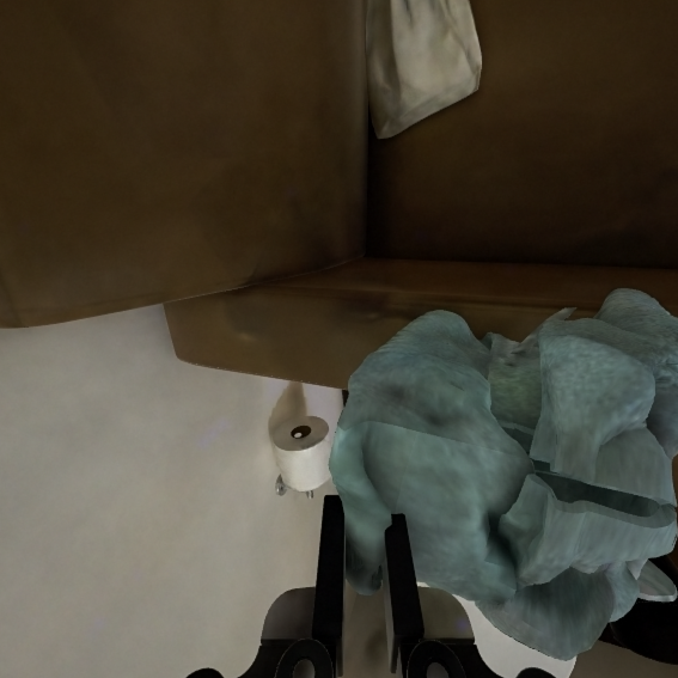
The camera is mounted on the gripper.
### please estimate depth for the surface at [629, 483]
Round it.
7cm.

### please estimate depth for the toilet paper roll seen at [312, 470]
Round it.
61cm.

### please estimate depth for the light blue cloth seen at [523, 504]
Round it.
8cm.

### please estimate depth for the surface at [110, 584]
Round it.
37cm.

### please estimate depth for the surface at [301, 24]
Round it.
25cm.

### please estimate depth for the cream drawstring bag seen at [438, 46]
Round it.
33cm.

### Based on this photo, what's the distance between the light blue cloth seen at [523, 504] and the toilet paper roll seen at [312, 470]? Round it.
58cm.

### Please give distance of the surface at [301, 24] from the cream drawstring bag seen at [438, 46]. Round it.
18cm.

